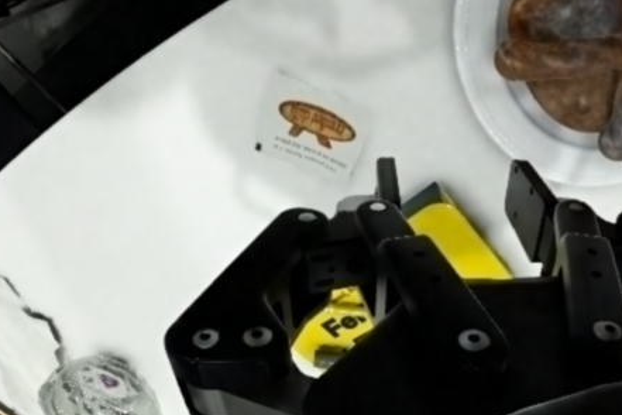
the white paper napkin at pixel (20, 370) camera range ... 39 cm
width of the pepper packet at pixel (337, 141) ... 6 cm
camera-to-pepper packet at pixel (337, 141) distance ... 28 cm
